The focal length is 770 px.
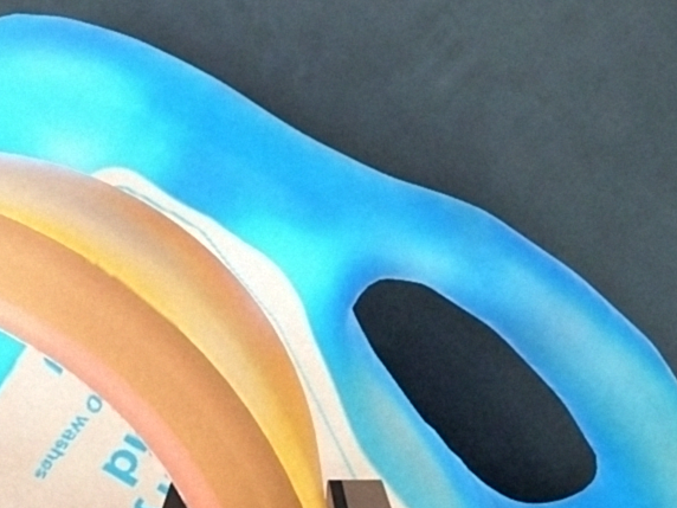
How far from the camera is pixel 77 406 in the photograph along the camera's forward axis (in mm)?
139

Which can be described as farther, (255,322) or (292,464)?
(255,322)

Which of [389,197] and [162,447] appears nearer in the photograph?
[162,447]

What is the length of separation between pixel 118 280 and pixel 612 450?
0.146 m

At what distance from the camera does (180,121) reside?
0.448ft

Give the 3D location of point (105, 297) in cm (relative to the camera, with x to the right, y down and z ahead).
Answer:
(-1.9, 0.4, 6.2)

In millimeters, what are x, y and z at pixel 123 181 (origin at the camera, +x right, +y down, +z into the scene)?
(-38, -13, 134)

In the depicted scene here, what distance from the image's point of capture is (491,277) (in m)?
0.165

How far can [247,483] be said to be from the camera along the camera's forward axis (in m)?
0.066

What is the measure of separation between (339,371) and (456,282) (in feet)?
0.116

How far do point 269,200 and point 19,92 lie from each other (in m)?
0.048

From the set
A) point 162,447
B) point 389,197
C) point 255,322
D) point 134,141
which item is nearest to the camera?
point 162,447

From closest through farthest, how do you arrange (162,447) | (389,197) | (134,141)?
1. (162,447)
2. (134,141)
3. (389,197)

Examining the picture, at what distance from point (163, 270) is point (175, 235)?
20 mm

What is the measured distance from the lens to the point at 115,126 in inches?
5.25

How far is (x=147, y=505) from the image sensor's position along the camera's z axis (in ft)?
0.470

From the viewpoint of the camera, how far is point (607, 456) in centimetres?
18.0

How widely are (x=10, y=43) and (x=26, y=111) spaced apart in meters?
0.015

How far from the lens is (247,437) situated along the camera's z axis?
0.214 feet

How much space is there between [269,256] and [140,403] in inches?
2.97

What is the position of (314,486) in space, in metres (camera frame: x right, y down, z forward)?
(-0.002, 0.023, 0.076)

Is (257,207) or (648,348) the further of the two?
(648,348)

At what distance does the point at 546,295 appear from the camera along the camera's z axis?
167mm
